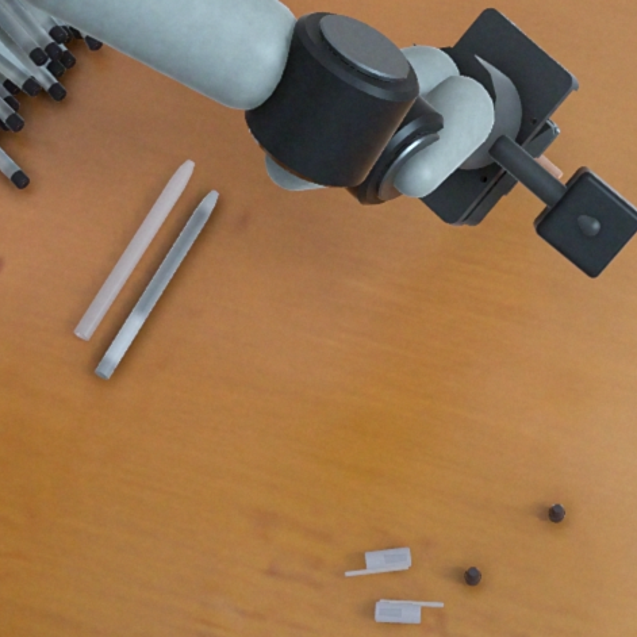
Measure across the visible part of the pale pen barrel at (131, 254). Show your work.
True span ≈ 12.7 cm
Opposite edges: (79, 337), (191, 161)
Span in the image = sqrt((191 - 79)^2 + (337 - 161)^2) = 209 px
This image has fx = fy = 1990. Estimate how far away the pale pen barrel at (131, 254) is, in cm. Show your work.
Distance = focal length * true span / span in the image = 1990 * 12.7 / 209 = 120.9 cm
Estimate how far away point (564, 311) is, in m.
1.138
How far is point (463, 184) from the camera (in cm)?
105.1
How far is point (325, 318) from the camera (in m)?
1.137
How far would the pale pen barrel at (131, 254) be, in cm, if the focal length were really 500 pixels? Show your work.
Distance = focal length * true span / span in the image = 500 * 12.7 / 209 = 30.4 cm
